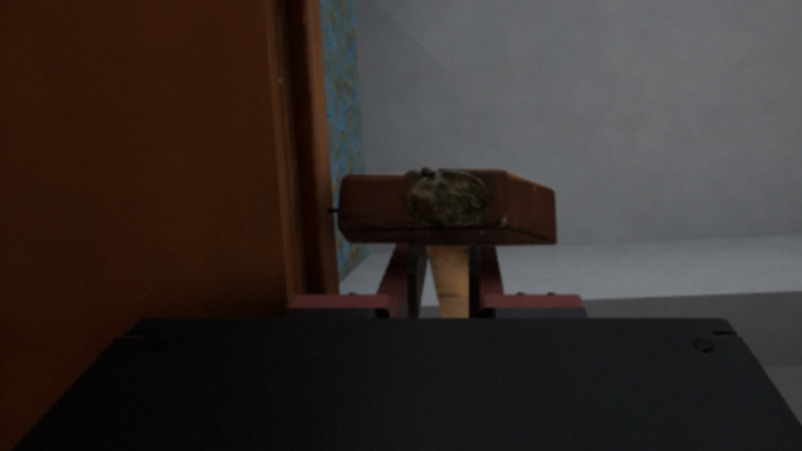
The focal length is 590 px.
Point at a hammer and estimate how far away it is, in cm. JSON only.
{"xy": [511, 200], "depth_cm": 17.8}
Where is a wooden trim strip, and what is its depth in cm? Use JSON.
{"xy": [309, 129], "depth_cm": 17.2}
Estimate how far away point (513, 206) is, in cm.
17.8
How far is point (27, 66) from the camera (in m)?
0.163
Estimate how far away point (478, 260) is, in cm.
18.5
